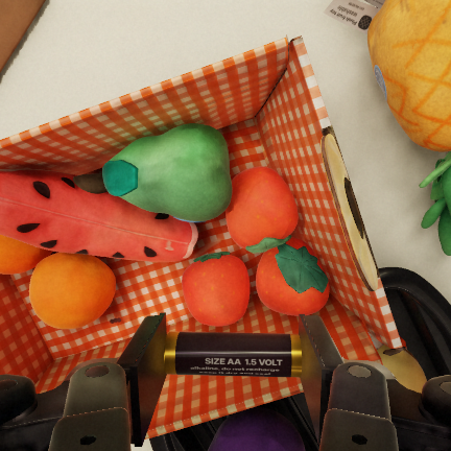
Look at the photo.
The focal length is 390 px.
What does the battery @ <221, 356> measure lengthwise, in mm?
around 45 mm
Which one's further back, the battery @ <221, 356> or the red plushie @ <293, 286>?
It's the red plushie.
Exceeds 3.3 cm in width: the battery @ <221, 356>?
no
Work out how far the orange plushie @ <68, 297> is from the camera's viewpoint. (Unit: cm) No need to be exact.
25 cm.
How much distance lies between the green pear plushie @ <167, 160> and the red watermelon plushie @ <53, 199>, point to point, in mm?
Straight line: 69 mm.
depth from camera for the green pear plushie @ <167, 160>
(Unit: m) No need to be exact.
I'd estimate 0.22 m.
